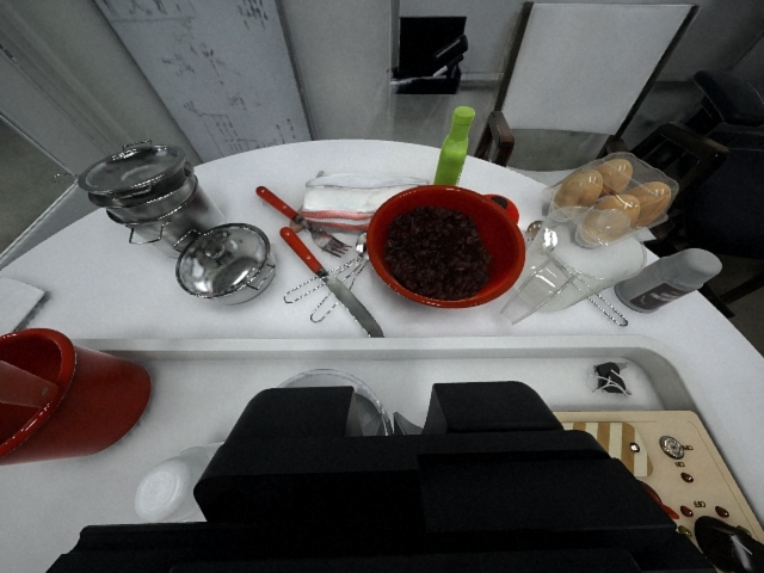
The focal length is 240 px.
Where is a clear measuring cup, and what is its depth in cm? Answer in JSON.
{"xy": [566, 271], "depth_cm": 20.3}
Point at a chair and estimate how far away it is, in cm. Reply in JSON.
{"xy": [602, 92], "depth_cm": 80.2}
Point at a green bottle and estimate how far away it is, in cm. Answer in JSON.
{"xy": [464, 117], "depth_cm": 25.2}
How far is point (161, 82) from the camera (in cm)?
93.5
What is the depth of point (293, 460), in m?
0.034
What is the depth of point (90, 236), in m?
0.337
